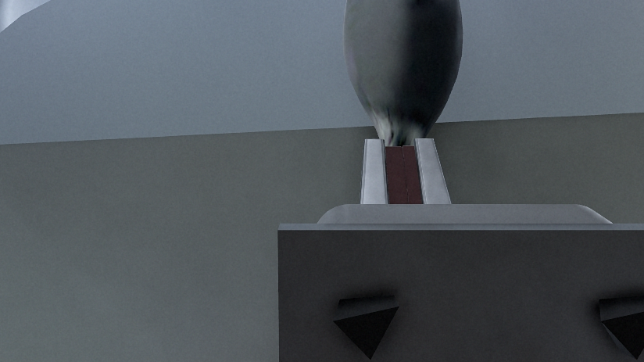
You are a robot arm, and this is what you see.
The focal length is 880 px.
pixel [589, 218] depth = 6.4 cm
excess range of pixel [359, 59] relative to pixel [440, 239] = 11.8 cm
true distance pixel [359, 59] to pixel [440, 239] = 12.1 cm
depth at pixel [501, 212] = 6.7 cm
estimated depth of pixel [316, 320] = 5.4 cm
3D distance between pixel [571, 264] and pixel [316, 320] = 1.6 cm
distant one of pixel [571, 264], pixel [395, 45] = Pixel [395, 45]
